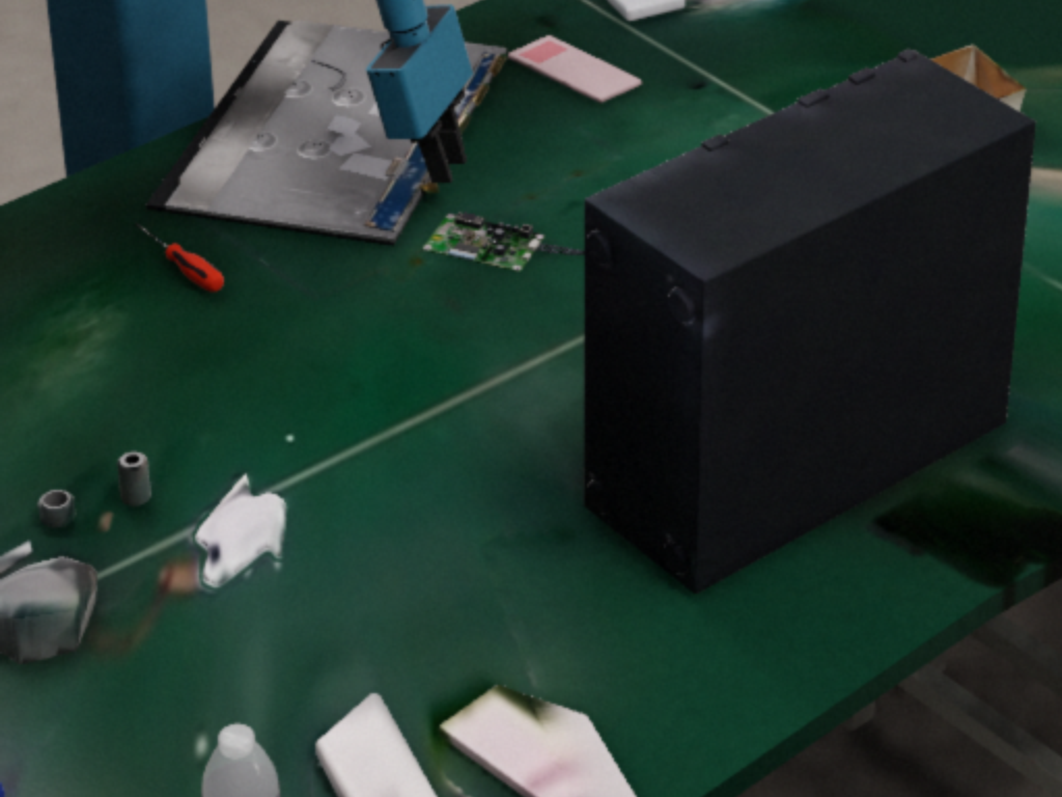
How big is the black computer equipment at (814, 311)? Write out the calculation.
Actual span ≈ 46.7 cm
Edge pixels: (584, 422), (1026, 209)
Span in pixels = √((1026 - 584)² + (422 - 209)²) = 491 px
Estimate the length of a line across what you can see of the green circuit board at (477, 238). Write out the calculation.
Actual span ≈ 11.6 cm
Edge pixels: (435, 229), (535, 251)
Span in pixels = √((535 - 435)² + (251 - 229)²) = 102 px
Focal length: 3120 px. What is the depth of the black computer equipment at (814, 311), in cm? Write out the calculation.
Distance from the camera = focal length × actual span / span in pixels = 3120 × 46.7 / 491 = 296.7 cm
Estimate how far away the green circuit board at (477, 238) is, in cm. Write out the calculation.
Distance from the camera = focal length × actual span / span in pixels = 3120 × 11.6 / 102 = 354.8 cm
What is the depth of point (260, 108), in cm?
357.9
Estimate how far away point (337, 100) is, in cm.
359.6
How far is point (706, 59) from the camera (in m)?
3.71
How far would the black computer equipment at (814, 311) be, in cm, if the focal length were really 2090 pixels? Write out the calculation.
Distance from the camera = focal length × actual span / span in pixels = 2090 × 46.7 / 491 = 198.8 cm
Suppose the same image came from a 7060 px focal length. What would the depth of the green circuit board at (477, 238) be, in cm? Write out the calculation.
Distance from the camera = focal length × actual span / span in pixels = 7060 × 11.6 / 102 = 802.9 cm
